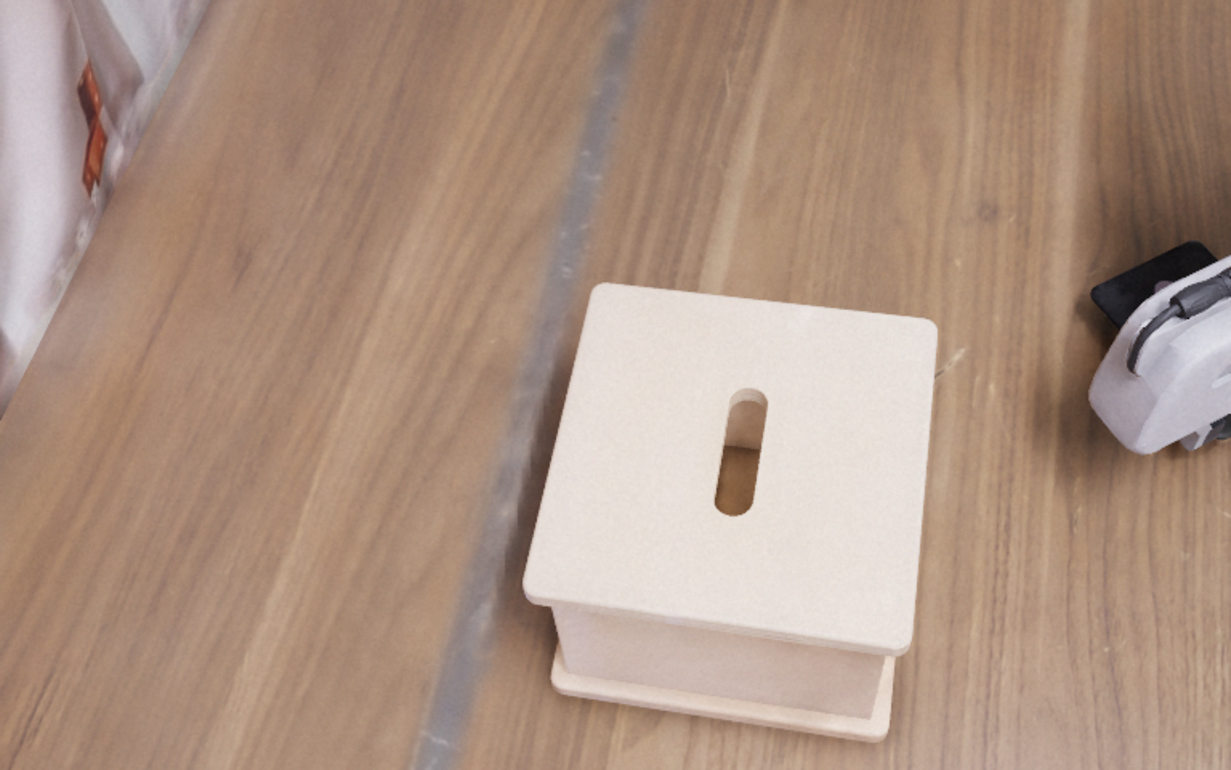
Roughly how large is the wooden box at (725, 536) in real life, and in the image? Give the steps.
Physical size: about 18.2 cm
Edge pixels: (705, 716), (752, 298)
Apparent size = sqrt((752 - 705)^2 + (716 - 298)^2) = 421 px
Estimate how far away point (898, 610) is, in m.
0.551
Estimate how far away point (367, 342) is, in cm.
76.8
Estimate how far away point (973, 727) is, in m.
0.638
